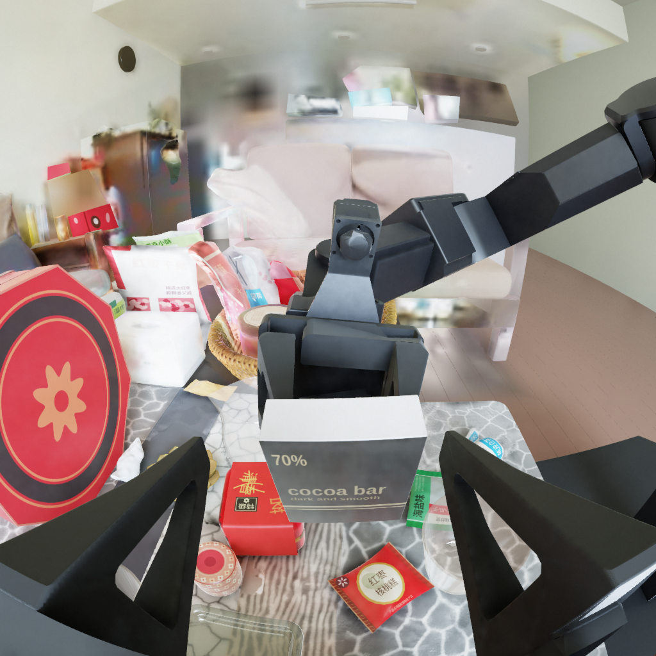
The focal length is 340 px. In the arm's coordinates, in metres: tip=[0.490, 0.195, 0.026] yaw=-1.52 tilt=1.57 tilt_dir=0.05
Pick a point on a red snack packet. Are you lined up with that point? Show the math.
Red snack packet: at (389, 589)
Where the gripper would land if it went straight down: (324, 474)
Offset right in the picture ≈ 0.052 m
Offset up in the picture ≈ 0.028 m (as if seen from straight overhead; perspective puts the point's pixel below the landing spot)
Picture right, in the arm's axes = (cos(yaw), sin(yaw)) = (cos(-1.52), sin(-1.52)) = (0.051, -0.999)
Picture up, in the arm's axes = (-sin(yaw), cos(yaw)) = (0.999, 0.051)
Move = offset right * picture right + offset up * picture up = 0.052 * (0.051, -0.999) + 0.028 * (0.999, 0.051) = (0.031, -0.051) m
New position = tip + move = (0.490, 0.195) + (0.031, -0.051) = (0.521, 0.144) m
Distance to move = sqrt(0.031^2 + (-0.051)^2) = 0.060 m
Lined up (within 0.02 m)? 0.060 >= 0.02, so no
